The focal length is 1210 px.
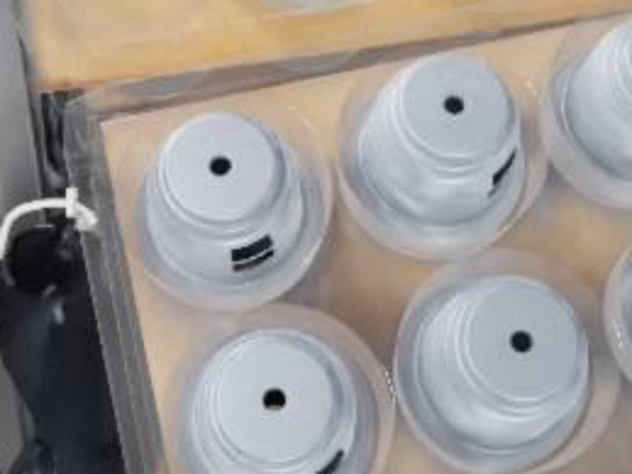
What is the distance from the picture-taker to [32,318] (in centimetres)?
86.5

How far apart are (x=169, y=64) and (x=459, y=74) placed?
23.2cm

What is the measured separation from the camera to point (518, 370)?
1.643 ft

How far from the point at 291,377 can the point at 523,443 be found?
12.6 centimetres

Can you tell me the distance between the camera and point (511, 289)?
510 millimetres

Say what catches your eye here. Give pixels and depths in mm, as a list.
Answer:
- black pouch (59, 340): 831 mm
- stepped grey cup (235, 379): 497 mm

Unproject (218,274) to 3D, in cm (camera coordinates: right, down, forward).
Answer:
(-4.5, 1.7, 56.3)

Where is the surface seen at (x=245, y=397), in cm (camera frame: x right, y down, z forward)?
(-2.8, 6.4, 49.5)

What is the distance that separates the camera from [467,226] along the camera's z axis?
1.922 feet

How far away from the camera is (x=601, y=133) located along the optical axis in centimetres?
57.1

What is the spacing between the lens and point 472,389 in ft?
1.66

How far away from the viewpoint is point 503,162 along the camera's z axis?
54.5cm

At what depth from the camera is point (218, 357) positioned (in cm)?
51.9
